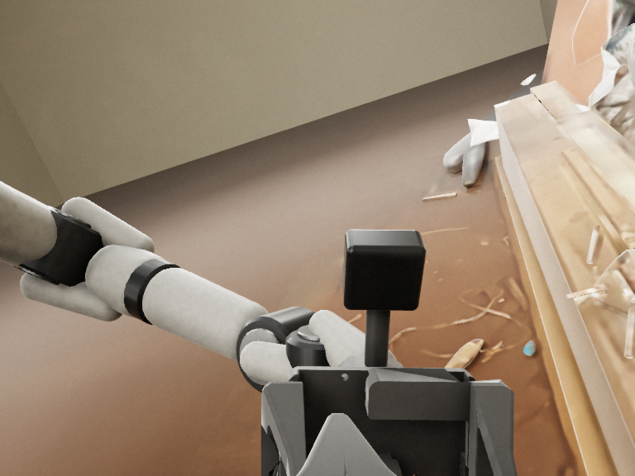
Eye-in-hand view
### Could you estimate how far pixel (50, 236) is from the camera? Answer in a sentence.
Pixel (50, 236) has a depth from the camera of 50.1 centimetres.

### How far is the pointed wood chip @ (456, 360) from where the picture was taken? Answer in a sentence.
From the viewpoint of this photo, the pointed wood chip @ (456, 360) is 75.7 centimetres away.

### Which one is less deep in the scene, pixel (173, 336) or pixel (298, 404)? Answer in a sentence.
Between pixel (173, 336) and pixel (298, 404), the one more in the foreground is pixel (298, 404).

### Pixel (49, 435) is less than 200 centimetres from camera, true? Reply YES or NO.
YES

### What's the spatial distance between pixel (49, 435) and the pointed wood chip @ (456, 360)? Answer in a sentence.
Pixel (49, 435) and the pointed wood chip @ (456, 360) sit about 79.9 centimetres from each other.

